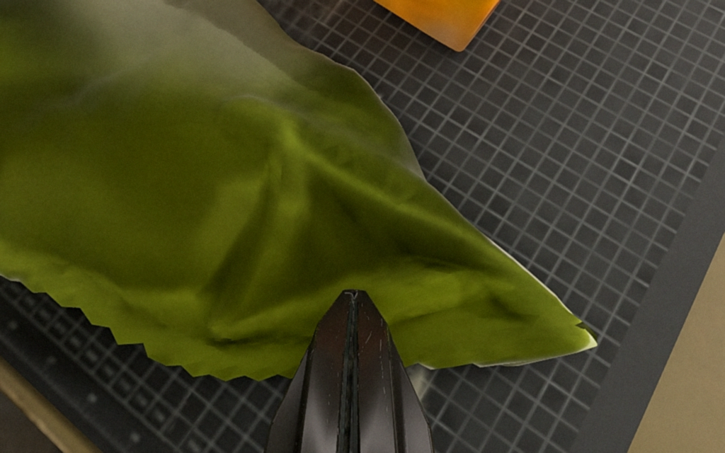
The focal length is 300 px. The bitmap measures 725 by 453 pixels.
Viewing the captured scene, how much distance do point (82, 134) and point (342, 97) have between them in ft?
0.344

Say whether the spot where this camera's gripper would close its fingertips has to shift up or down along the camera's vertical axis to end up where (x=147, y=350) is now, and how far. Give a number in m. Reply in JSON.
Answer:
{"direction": "down", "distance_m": 0.020}

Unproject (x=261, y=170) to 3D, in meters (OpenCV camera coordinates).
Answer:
(-0.039, -0.022, 0.119)

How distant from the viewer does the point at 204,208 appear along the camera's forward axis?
0.115 metres

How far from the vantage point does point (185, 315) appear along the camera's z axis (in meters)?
0.110

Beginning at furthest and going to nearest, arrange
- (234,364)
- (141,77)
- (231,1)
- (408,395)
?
(231,1), (141,77), (234,364), (408,395)

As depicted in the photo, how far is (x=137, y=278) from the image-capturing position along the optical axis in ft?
0.364

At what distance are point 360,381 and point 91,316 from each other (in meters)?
0.105

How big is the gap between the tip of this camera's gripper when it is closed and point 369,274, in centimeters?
1.3

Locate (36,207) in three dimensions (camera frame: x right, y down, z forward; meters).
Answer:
(-0.123, -0.007, 0.115)

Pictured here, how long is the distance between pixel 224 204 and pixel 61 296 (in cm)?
6.6

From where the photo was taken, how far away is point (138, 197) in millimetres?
114

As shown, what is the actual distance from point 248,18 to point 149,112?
0.076 m

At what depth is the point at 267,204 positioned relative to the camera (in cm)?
11.5

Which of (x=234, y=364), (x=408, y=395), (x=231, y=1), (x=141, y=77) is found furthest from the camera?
(x=231, y=1)

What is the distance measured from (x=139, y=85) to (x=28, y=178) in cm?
5.4

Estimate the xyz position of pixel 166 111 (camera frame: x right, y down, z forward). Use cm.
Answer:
(-7.7, -4.5, 11.9)

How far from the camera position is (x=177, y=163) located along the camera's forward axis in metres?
0.117

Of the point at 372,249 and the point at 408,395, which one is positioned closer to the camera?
the point at 408,395

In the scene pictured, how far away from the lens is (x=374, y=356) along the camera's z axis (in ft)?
0.223

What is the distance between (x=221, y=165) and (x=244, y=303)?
5.3 centimetres

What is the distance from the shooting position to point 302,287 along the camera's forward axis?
10.7 cm

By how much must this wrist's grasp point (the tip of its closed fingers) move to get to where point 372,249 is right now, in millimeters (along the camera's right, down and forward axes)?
(6, -13, 14)

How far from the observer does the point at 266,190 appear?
118mm

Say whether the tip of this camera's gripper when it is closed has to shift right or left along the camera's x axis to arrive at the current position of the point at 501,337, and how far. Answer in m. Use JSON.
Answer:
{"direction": "right", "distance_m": 0.051}

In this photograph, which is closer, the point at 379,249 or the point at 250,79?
the point at 379,249

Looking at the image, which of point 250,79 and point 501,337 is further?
point 250,79
